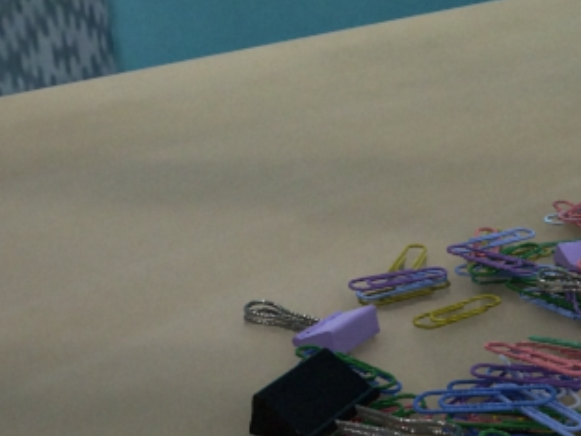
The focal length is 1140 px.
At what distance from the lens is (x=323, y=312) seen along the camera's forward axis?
0.295 meters

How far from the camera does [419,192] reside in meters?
0.391

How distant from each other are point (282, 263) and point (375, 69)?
285mm

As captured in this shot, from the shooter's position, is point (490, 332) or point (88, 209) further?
point (88, 209)

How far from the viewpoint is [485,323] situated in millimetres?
286

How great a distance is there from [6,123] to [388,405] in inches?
11.97

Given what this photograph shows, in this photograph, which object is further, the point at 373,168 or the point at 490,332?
the point at 373,168

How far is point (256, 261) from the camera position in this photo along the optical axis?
1.085ft

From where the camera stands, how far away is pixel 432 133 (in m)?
0.468

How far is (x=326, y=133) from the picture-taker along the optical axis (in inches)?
18.54

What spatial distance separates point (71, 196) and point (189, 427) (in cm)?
17.2

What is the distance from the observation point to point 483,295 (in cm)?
29.8

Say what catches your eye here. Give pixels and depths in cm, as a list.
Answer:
- purple binder clip [360,328]: 27.4 cm

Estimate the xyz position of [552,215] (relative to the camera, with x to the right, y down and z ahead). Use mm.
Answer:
(82, -1, 354)

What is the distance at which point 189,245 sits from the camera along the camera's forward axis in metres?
0.345

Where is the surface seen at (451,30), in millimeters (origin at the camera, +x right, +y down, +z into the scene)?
(101, -117, 709)

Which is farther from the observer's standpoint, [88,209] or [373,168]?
[373,168]

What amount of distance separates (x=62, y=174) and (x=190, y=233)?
86 millimetres
